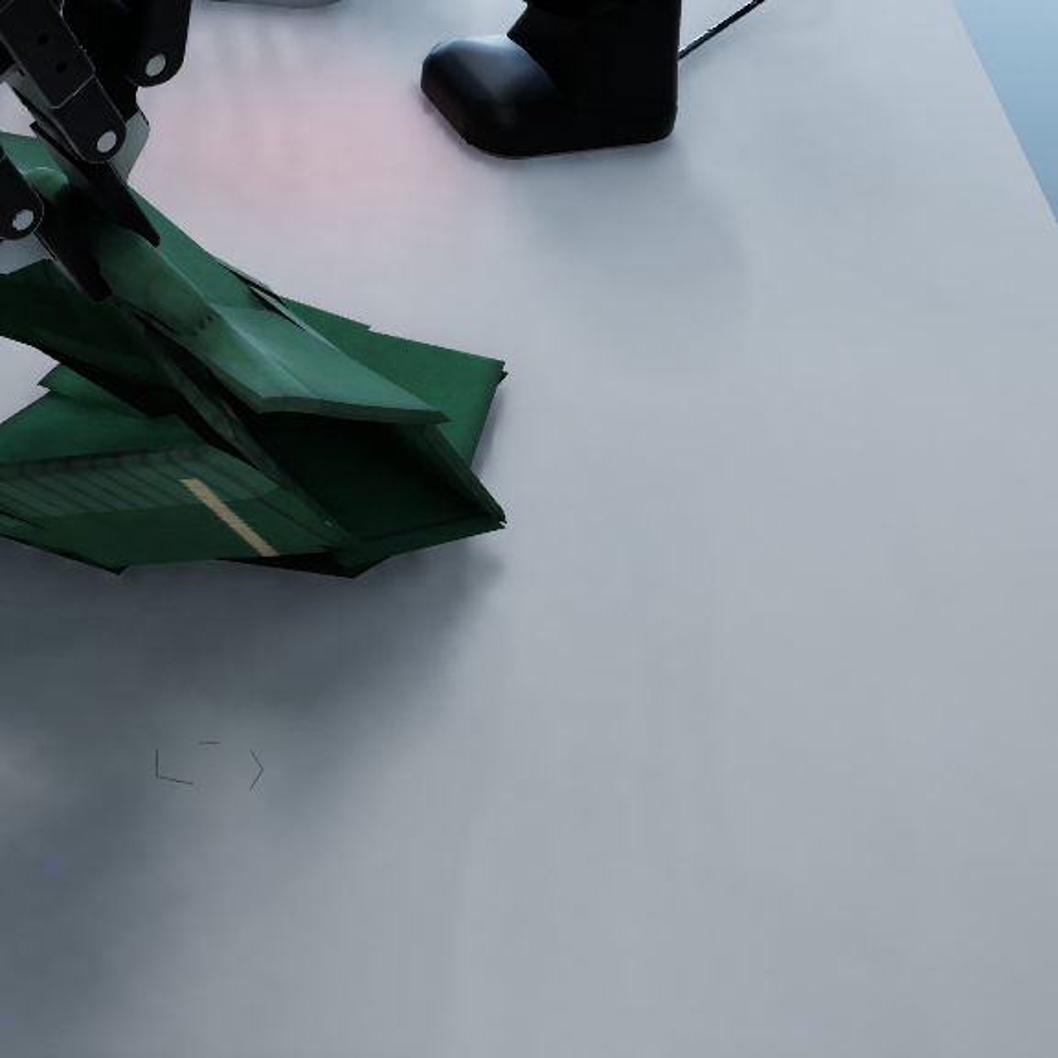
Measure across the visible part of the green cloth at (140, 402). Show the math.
True span ≈ 9.4 cm
Endpoints: (87, 563), (194, 241)
Span in the image = √((194 - 87)² + (563 - 241)²) = 339 px
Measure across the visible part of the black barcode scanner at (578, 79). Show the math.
True span ≈ 11.0 cm
Endpoints: (421, 79), (677, 79)
Span in the image = 677 - 421 = 256 px
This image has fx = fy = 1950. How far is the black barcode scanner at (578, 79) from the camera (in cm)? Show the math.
Distance = focal length · true span / span in the image = 1950 · 11.0 / 256 = 83.8 cm
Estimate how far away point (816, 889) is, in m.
0.52
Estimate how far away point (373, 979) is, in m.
0.48
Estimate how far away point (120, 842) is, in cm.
50.7
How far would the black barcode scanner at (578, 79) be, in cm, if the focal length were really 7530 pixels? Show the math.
Distance = focal length · true span / span in the image = 7530 · 11.0 / 256 = 323.6 cm
